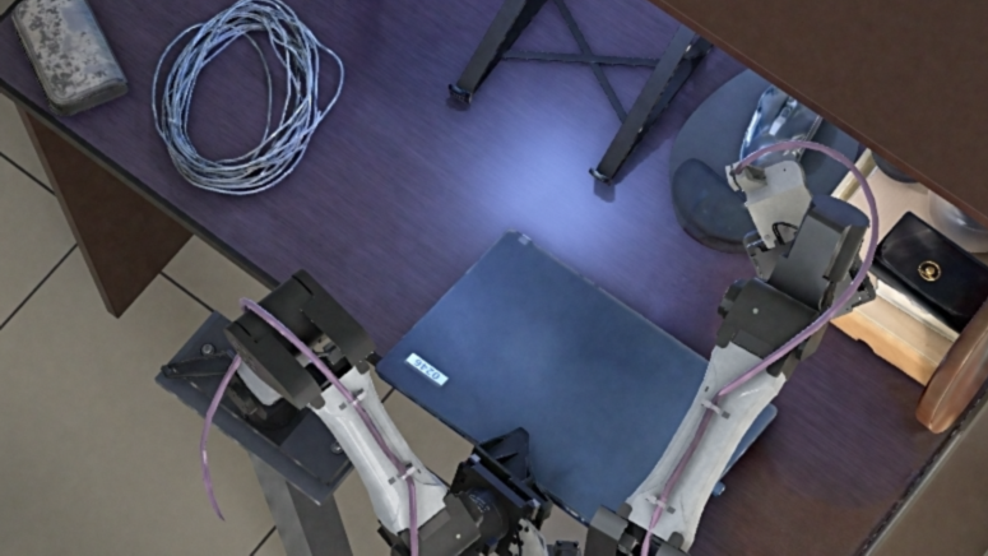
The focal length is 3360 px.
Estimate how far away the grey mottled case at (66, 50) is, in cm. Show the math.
Real size ≈ 8.6 cm
Edge pixels: (31, 68), (103, 32)
Size in the image = √((103 - 31)² + (68 - 32)²) = 80 px
Distance = focal length × real size / size in the image = 3360 × 8.6 / 80 = 361.2 cm
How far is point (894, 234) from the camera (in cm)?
339.2
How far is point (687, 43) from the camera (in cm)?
355.8
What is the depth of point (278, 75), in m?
3.643
